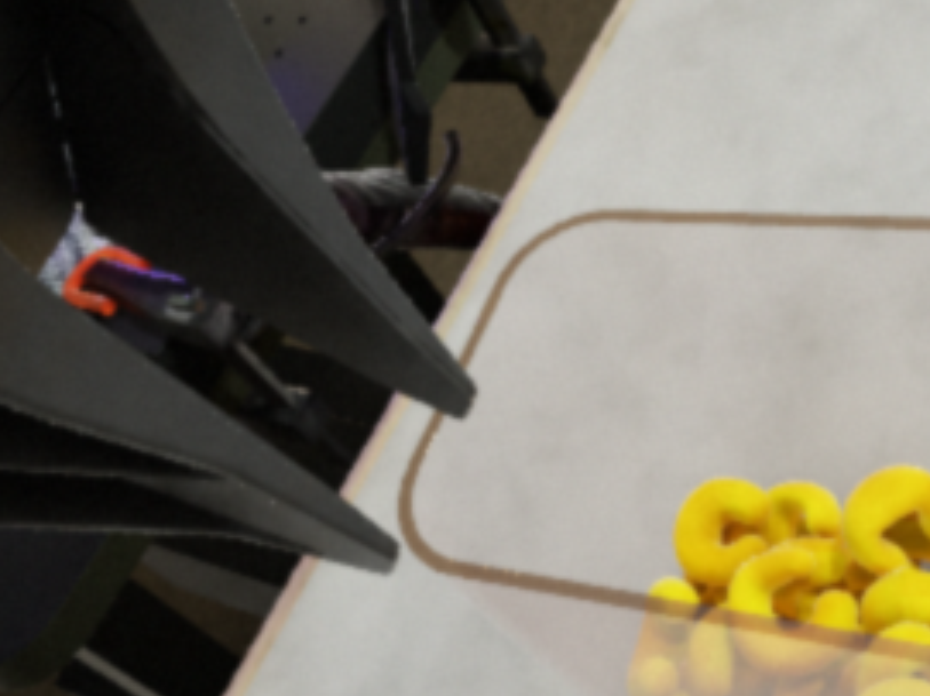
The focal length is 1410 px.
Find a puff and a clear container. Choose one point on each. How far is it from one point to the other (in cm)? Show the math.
Puff: pixel (708, 512), depth ≈ 41.5 cm
Clear container: pixel (763, 344), depth ≈ 37.0 cm
Offset in the image plane ≈ 5.0 cm
Depth offset = 41.5 - 37.0 = 4.5 cm
Distance = sqrt(offset in the image plane^2 + depth offset^2) = sqrt(5.0^2 + 4.5^2) = 6.7 cm
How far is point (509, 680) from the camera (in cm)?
46.4
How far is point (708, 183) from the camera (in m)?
0.563
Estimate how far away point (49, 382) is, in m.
0.187
